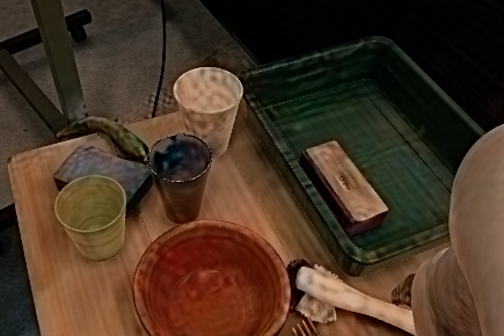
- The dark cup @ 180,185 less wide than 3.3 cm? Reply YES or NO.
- NO
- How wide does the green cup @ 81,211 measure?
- 7.5 cm
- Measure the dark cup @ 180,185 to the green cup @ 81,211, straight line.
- 13.8 cm
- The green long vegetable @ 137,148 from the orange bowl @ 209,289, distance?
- 22.5 cm
